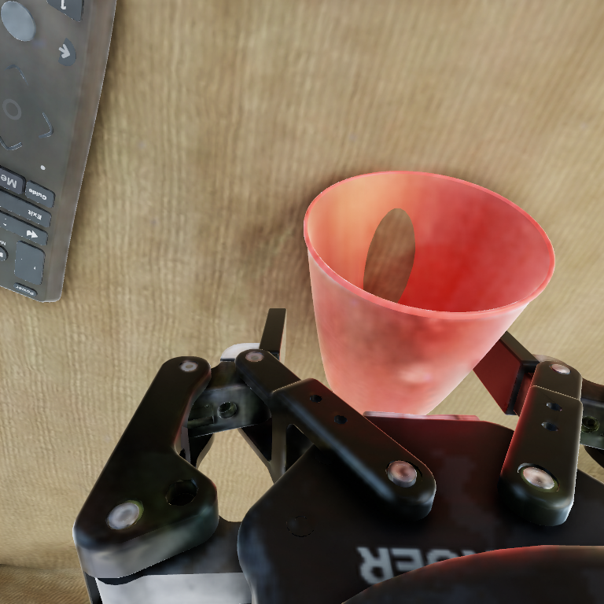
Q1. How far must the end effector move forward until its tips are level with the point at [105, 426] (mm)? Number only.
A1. 40

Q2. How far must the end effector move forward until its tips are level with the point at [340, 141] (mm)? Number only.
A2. 6

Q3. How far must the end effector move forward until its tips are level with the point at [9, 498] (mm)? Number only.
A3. 51

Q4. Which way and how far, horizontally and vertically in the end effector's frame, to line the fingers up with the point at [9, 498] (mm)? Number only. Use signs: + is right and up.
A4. [-251, -172]

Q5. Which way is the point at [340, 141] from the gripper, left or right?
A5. left

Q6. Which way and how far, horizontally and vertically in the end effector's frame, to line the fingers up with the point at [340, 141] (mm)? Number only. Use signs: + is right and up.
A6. [-17, 74]

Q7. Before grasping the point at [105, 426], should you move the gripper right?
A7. no

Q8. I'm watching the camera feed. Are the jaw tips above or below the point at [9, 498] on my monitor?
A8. above

